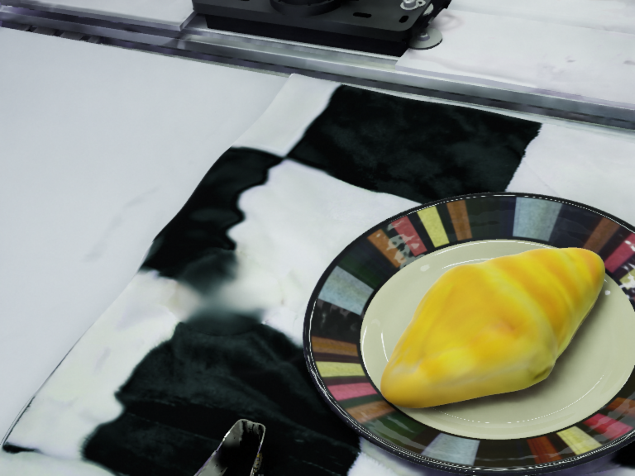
the spot at pixel 58,339 vs the yellow croissant at 458,320, which is further away
The spot at pixel 58,339.

With the spot at pixel 440,286 as zero, what's the depth of the spot at pixel 352,178?
by 153 mm

Judge whether the spot at pixel 201,448 lies more than 1000 mm away from the camera. (Y/N)
N

Which is closest to the camera between the spot at pixel 144,278 and the spot at pixel 520,430?
the spot at pixel 520,430

I want to know how far the spot at pixel 179,402 is from the camera.
It's roughly 690 mm from the lens.

What distance separates the yellow croissant at 458,320 from the spot at pixel 179,402?
Looks like 168 mm.

